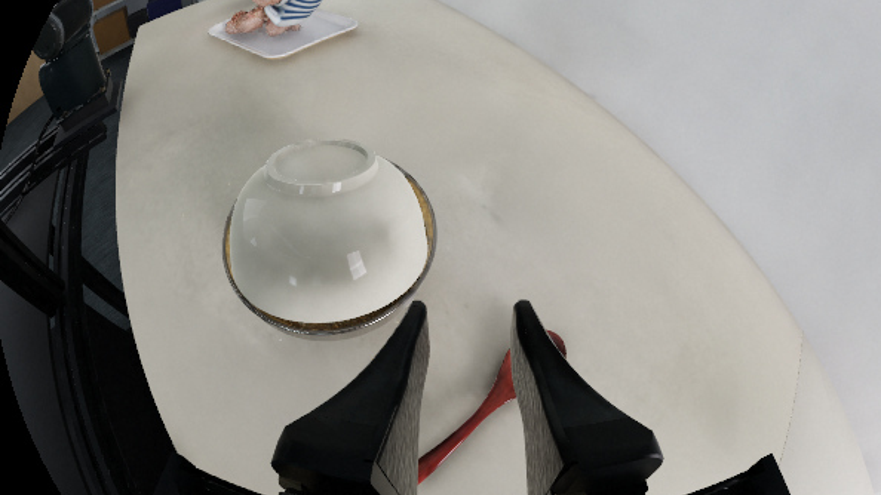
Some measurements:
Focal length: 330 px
Q1. Relative to the gripper's current aim, how far over and up or down is the red-brown spoon, in inches? A rough figure will do. Answer in a sentence.
A1. The sideways and vertical offset from the gripper's axis to the red-brown spoon is 1 inch right and 4 inches down.

Q2. I need the approach-axis distance from the fingertips to the red-brown spoon. (in inches) A rough figure will do. Answer in a sentence.
A2. The approach-axis offset between the TCP and the red-brown spoon is 2 inches.

Q3. sideways move needed to align with the point at (319, 88), in inches? A rough figure will do. Answer in a sentence.
A3. Measured sideways from the fingers, the position of the point at (319, 88) is 8 inches left.

Q4. Looking at the gripper, is the white bowl at (321, 211) off to its left or its right? Answer in a sentence.
A4. From the hand's current position, the white bowl at (321, 211) is to the left.

Q5. How far forward is the point at (570, 273), measured from the fingertips along where the gripper points, in inches? A rough figure will do. Answer in a sentence.
A5. Moving straight along its axis, the tool tip reaches the level of the point at (570, 273) after 6 inches.

